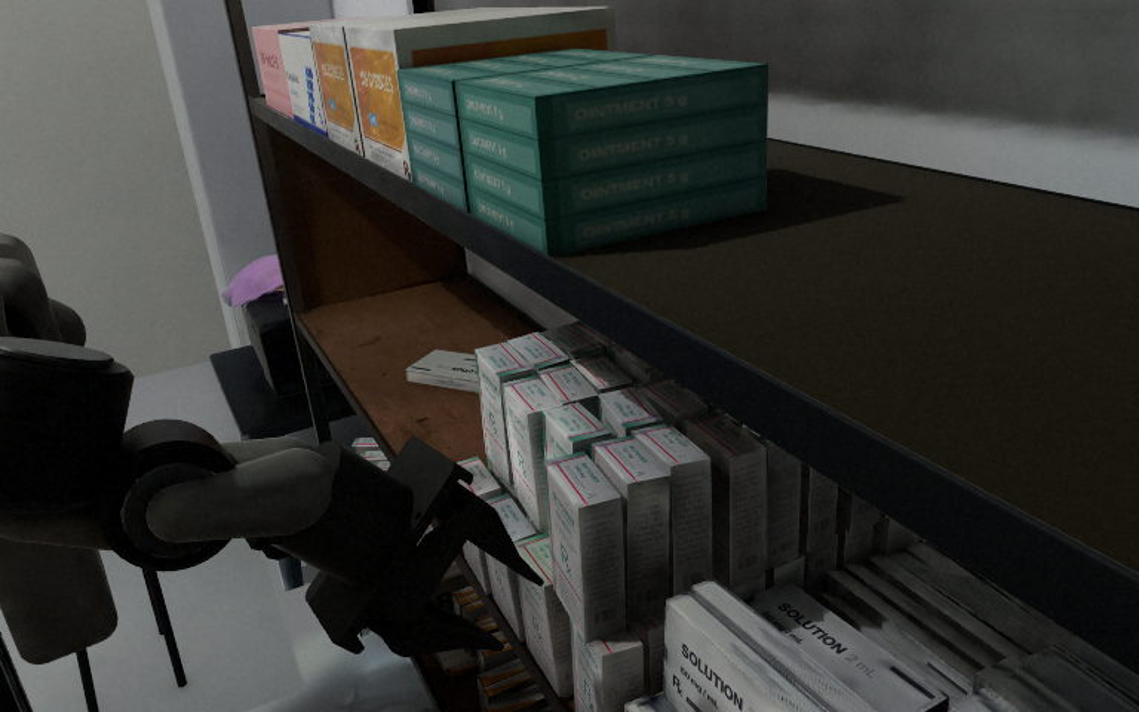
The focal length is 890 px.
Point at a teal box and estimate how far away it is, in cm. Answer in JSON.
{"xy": [632, 171], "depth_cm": 52.7}
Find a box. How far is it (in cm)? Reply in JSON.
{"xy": [880, 564], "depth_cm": 70.7}
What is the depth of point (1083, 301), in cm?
40.1
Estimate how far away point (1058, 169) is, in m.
0.57
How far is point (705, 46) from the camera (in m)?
0.88
